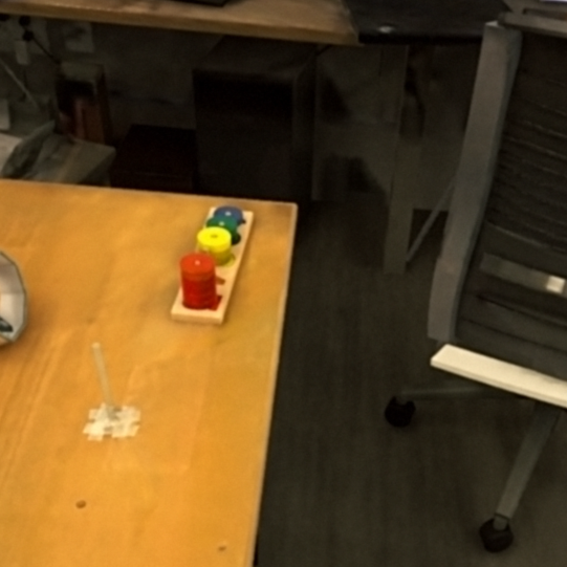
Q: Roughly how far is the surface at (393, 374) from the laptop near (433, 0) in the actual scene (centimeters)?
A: 82
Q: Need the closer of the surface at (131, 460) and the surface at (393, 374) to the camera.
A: surface at (131, 460)
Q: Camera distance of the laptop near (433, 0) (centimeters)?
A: 173
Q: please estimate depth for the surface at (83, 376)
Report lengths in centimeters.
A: 86
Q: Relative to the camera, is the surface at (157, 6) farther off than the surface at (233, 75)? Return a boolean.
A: False
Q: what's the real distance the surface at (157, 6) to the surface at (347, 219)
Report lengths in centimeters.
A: 97
